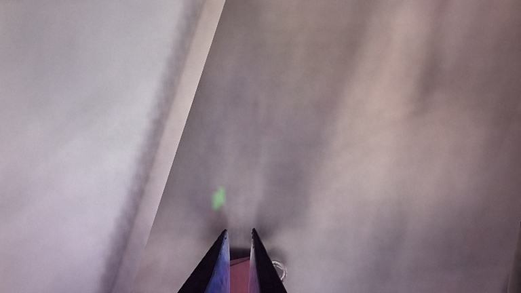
How far forward until the jaws are level with point (418, 99)?
A. 1.8 inches
B. 0.3 inches
C. 1.0 inches
D. 0.5 inches
Answer: C. 1.0 inches
Up or down in the image to point at point (418, 99)?
A. up
B. down
Answer: A. up
displacement to point (468, 159), fingertip origin, gripper axes
A. 3.9 inches to the right, 1.3 inches up, 0.5 inches forward
B. 3.9 inches to the left, 1.3 inches up, 0.5 inches forward
C. 3.9 inches to the right, 1.3 inches down, 0.5 inches forward
D. 3.9 inches to the left, 1.3 inches down, 0.5 inches forward
Answer: A. 3.9 inches to the right, 1.3 inches up, 0.5 inches forward
is point (361, 139) left of the jaws
A. No
B. Yes
Answer: A. No
Along the tool's pointing axis, how far past the tip is point (361, 139)?
A. 0.7 inches
B. 1.4 inches
Answer: A. 0.7 inches
What lateral offset separates point (418, 99) from the gripper's fingertips?
A. 3.0 inches to the right
B. 3.0 inches to the left
Answer: A. 3.0 inches to the right
